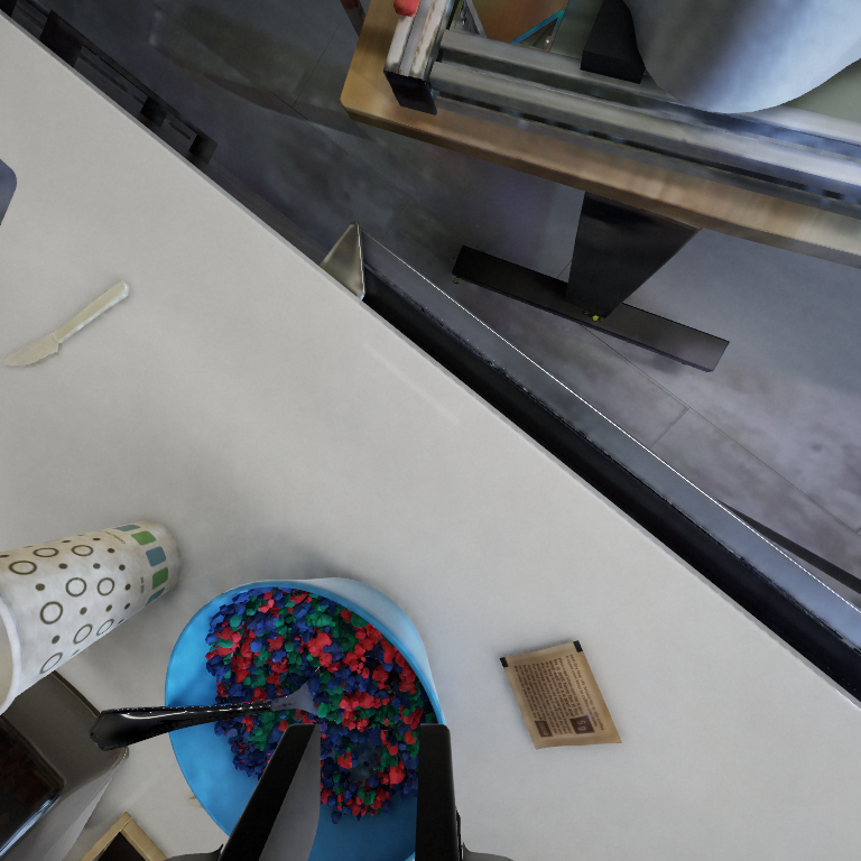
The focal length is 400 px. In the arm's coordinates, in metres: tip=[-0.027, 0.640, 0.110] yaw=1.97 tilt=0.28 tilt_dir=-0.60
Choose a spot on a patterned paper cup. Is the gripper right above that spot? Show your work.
Patterned paper cup: pixel (49, 581)
Spot straight below the gripper: (473, 523)
Gap right in the picture ≈ -0.227 m
Gap up in the picture ≈ -0.023 m
Picture right, in the arm's axes = (cos(yaw), sin(yaw)) = (cos(1.97), sin(1.97)) = (-0.389, 0.921)
Picture up, in the arm's axes = (-sin(yaw), cos(yaw)) = (-0.921, -0.389)
Move = gap right × picture right + gap up × picture up = -0.227 × (-0.389, 0.921) + (-0.023) × (-0.921, -0.389) = (0.109, -0.200) m
Target = tip + move = (-0.027, 0.640) + (0.109, -0.200) = (0.082, 0.440) m
Length of the move = √(0.109² + (-0.200)²) = 0.228 m
Lined up (within 0.02 m)? 0.228 ≥ 0.02, so no
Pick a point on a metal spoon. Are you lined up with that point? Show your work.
Metal spoon: pixel (167, 719)
Spot straight below the gripper: (473, 523)
Gap right in the picture ≈ -0.172 m
Gap up in the picture ≈ -0.111 m
Picture right, in the arm's axes = (cos(yaw), sin(yaw)) = (cos(1.97), sin(1.97)) = (-0.389, 0.921)
Picture up, in the arm's axes = (-sin(yaw), cos(yaw)) = (-0.921, -0.389)
Move = gap right × picture right + gap up × picture up = -0.172 × (-0.389, 0.921) + (-0.111) × (-0.921, -0.389) = (0.169, -0.115) m
Target = tip + move = (-0.027, 0.640) + (0.169, -0.115) = (0.142, 0.525) m
Length of the move = √(0.169² + (-0.115)²) = 0.204 m
Lined up (within 0.02 m)? 0.204 ≥ 0.02, so no
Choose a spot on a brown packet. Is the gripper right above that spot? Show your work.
Brown packet: pixel (566, 701)
Spot straight below the gripper: (473, 523)
Gap right in the picture ≈ 0.060 m
Gap up in the picture ≈ -0.103 m
Picture right, in the arm's axes = (cos(yaw), sin(yaw)) = (cos(1.97), sin(1.97)) = (-0.389, 0.921)
Picture up, in the arm's axes = (-sin(yaw), cos(yaw)) = (-0.921, -0.389)
Move = gap right × picture right + gap up × picture up = 0.060 × (-0.389, 0.921) + (-0.103) × (-0.921, -0.389) = (0.072, 0.095) m
Target = tip + move = (-0.027, 0.640) + (0.072, 0.095) = (0.045, 0.735) m
Length of the move = √(0.072² + 0.095²) = 0.119 m
Lined up (within 0.02 m)? 0.119 ≥ 0.02, so no
